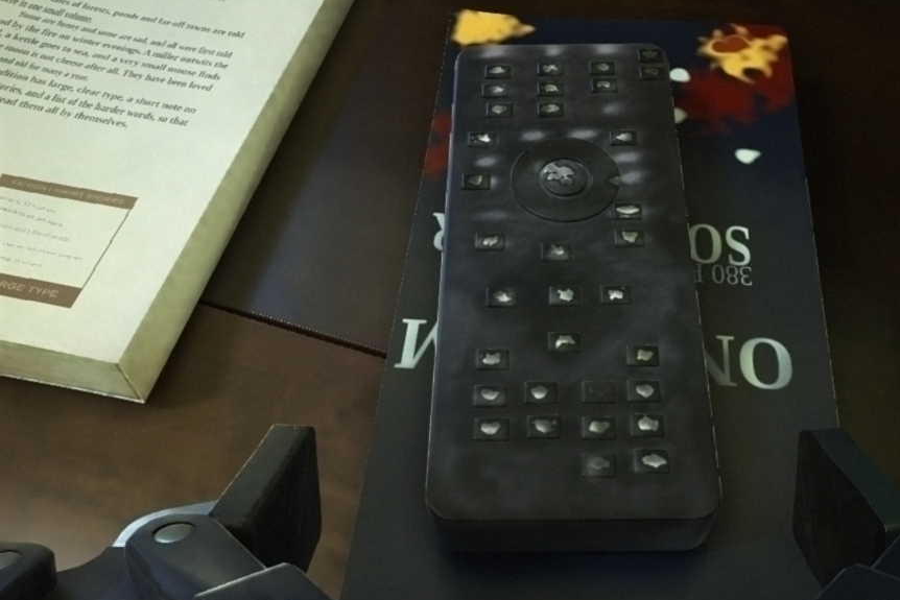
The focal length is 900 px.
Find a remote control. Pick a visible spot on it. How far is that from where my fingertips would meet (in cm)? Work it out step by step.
Where the fingertips would meet: pixel (556, 446), depth: about 17.3 cm
Remote control: pixel (515, 423), depth: about 18.5 cm
Forward = object depth - fingertip depth = 18.5 - 17.3 = 1.2 cm
Right of the fingertips: about -0.8 cm
Down from the fingertips: about -0.3 cm
Distance = sqrt(forward^2 + right^2 + down^2) = sqrt(1.2^2 + (-0.8)^2 + (-0.3)^2) = 1.5 cm
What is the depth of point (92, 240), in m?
0.252
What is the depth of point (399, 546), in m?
0.194
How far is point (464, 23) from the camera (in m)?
0.290
